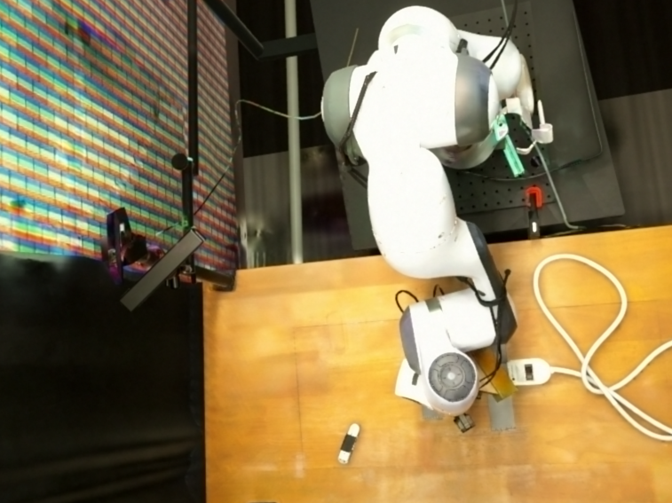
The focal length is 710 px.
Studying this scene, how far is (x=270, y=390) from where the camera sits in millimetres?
1580

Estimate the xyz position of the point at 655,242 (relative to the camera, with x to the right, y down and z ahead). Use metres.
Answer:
(0.628, -0.017, 1.412)

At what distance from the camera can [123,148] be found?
165.5 centimetres

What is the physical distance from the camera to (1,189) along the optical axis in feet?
3.98

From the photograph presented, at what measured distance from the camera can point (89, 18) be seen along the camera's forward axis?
1.58m

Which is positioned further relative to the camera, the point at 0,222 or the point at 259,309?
the point at 259,309

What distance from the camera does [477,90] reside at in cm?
82.8

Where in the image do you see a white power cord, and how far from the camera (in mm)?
[585, 366], 1368 mm

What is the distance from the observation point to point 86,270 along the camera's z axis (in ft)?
4.27

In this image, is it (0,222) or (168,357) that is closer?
(0,222)

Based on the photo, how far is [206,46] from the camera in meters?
2.28

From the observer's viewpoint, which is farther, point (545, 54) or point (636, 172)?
point (636, 172)

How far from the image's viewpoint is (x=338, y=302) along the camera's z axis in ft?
5.15

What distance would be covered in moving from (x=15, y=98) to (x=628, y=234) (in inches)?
46.88

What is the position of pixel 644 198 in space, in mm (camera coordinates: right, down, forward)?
(919, -159, 2144)

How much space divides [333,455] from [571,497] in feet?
1.58

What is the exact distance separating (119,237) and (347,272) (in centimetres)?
55.3

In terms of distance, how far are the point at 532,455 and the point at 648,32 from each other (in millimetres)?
1467
